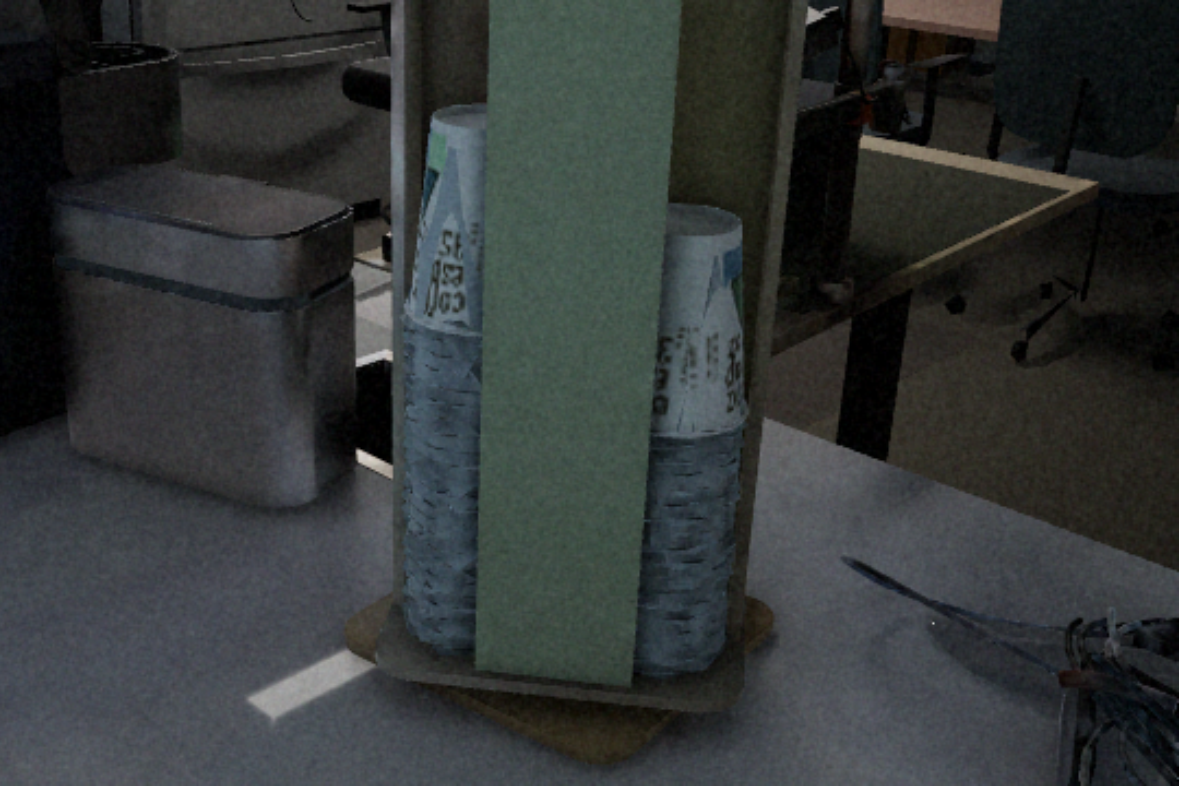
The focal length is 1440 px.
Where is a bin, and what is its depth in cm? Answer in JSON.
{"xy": [245, 359], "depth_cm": 107.4}
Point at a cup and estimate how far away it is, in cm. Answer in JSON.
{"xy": [448, 287], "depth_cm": 79.1}
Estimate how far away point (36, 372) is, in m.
1.234
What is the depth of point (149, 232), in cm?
107.5
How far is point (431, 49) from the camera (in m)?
0.831
